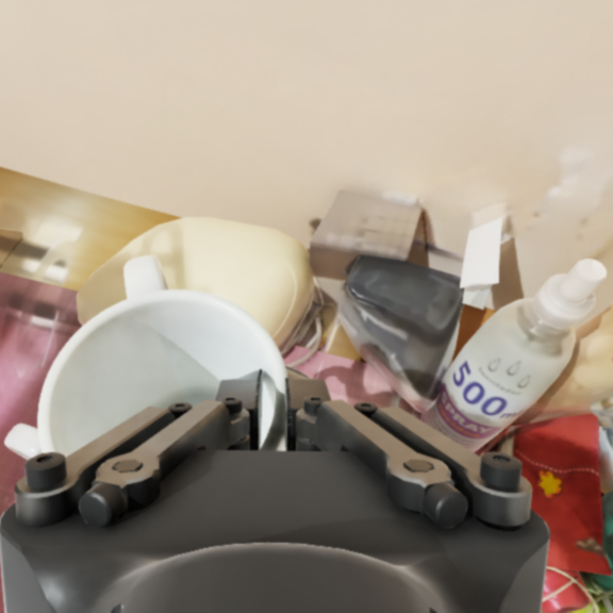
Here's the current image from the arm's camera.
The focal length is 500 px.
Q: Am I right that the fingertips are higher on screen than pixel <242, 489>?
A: yes
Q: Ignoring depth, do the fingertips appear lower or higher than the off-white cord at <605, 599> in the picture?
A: higher
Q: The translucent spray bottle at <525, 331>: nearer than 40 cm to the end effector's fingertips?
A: yes
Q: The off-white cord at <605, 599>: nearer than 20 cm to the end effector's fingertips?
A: no
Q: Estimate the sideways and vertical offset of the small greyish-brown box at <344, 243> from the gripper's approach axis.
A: right by 6.8 cm and up by 4.0 cm
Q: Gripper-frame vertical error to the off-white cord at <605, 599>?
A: down by 23.3 cm
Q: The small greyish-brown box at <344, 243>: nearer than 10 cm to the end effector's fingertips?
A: no
